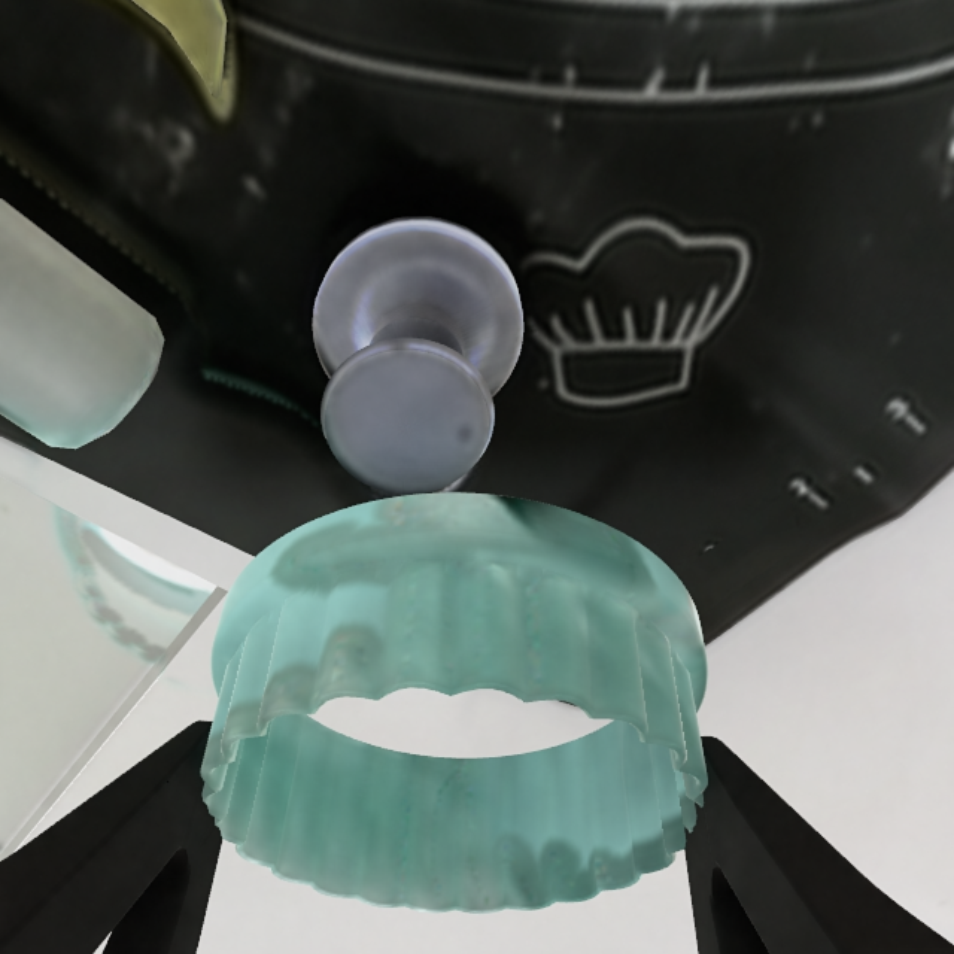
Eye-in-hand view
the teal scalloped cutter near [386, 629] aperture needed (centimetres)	5.6
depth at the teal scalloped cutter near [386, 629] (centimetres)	8.7
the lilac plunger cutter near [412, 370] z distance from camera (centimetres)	10.5
